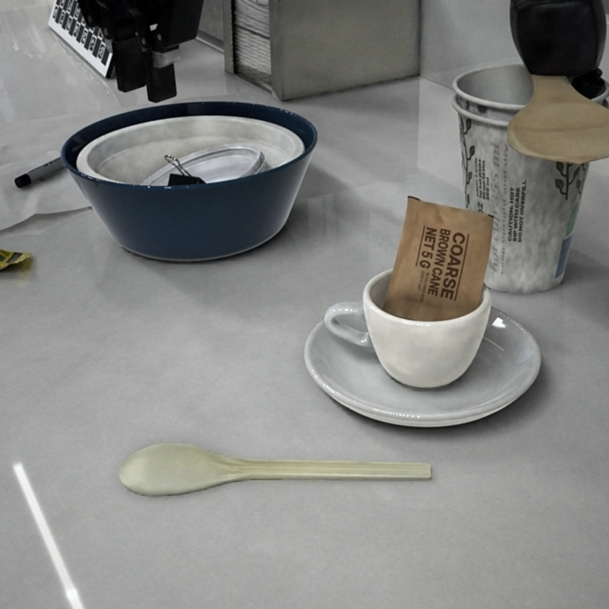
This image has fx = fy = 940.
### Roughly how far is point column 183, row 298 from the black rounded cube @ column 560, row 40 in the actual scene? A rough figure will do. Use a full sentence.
The actual distance between point column 183, row 298 and the black rounded cube @ column 560, row 40 is close to 11 inches.

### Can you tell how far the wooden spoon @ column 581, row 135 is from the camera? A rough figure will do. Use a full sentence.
The wooden spoon @ column 581, row 135 appears at a camera distance of 18 inches.

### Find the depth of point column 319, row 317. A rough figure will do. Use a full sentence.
The camera is separated from point column 319, row 317 by 22 inches.

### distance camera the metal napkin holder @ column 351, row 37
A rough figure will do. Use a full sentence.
The metal napkin holder @ column 351, row 37 has a depth from the camera of 37 inches.

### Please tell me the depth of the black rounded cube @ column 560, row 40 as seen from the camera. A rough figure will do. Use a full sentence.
The black rounded cube @ column 560, row 40 is at a depth of 20 inches.

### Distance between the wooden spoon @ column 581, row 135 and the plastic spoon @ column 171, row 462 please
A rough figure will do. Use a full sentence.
The actual distance between the wooden spoon @ column 581, row 135 and the plastic spoon @ column 171, row 462 is close to 10 inches.

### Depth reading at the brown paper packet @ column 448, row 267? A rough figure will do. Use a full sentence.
The depth of the brown paper packet @ column 448, row 267 is 18 inches.

